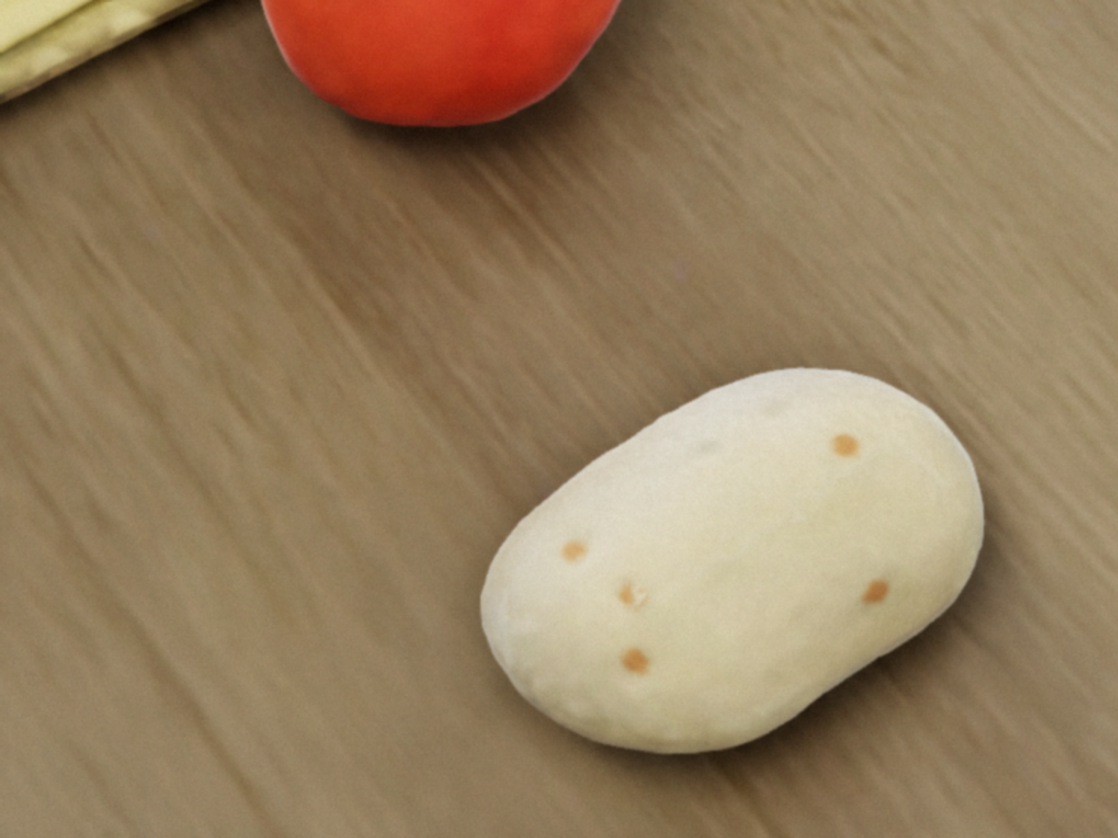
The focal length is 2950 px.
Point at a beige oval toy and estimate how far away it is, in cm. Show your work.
Location: (848, 560)
Opposite edges: (527, 701), (942, 421)
Size in the image = √((942 − 527)² + (701 − 421)²) = 501 px
Physical size ≈ 5.8 cm
Depth = focal length × physical size / size in the image = 2950 × 5.8 / 501 = 34.2 cm
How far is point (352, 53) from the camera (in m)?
0.376
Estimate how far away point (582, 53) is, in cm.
38.9
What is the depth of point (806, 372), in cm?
35.1
